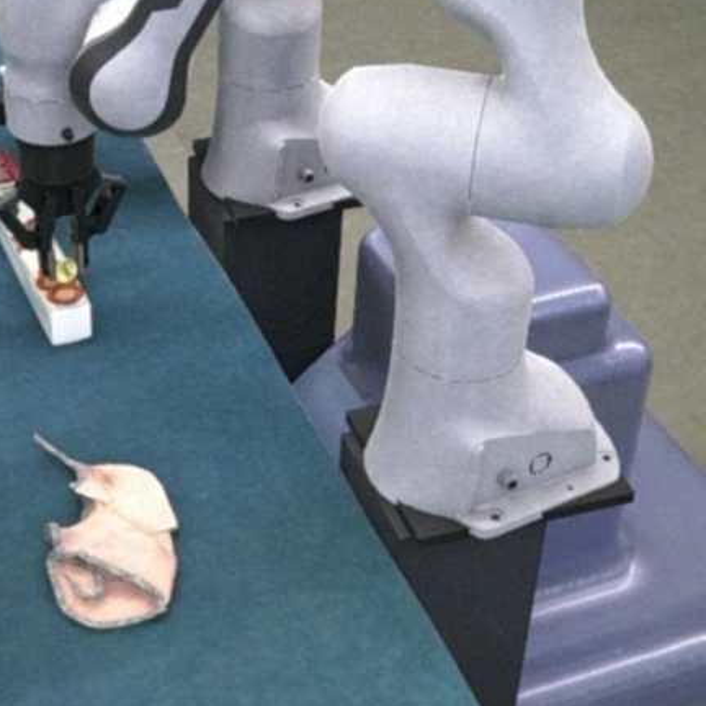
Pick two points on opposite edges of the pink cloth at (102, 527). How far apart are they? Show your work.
True size ≈ 11.4 cm
Edge pixels: (44, 534), (176, 520)
Size in pixels = √((176 − 44)² + (534 − 520)²) = 133 px
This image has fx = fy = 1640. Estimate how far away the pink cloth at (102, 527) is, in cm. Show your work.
Depth = focal length × true size ÷ size in pixels = 1640 × 11.4 ÷ 133 = 140.6 cm
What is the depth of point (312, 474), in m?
1.453
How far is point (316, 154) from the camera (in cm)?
178.8
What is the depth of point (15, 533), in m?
1.391
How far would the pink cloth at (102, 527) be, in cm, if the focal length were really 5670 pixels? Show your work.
Depth = focal length × true size ÷ size in pixels = 5670 × 11.4 ÷ 133 = 486.0 cm
